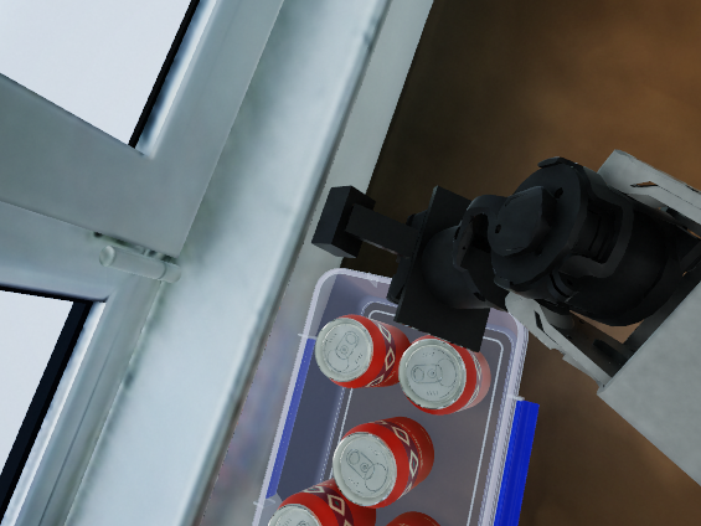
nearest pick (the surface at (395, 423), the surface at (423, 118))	The surface at (395, 423)
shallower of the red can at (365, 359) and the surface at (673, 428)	The surface at (673, 428)
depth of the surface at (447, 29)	61.0 cm
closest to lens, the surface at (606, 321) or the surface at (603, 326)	The surface at (606, 321)
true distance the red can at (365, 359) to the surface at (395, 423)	7.4 cm
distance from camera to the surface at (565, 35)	55.3 cm
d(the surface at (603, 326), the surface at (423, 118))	29.8 cm
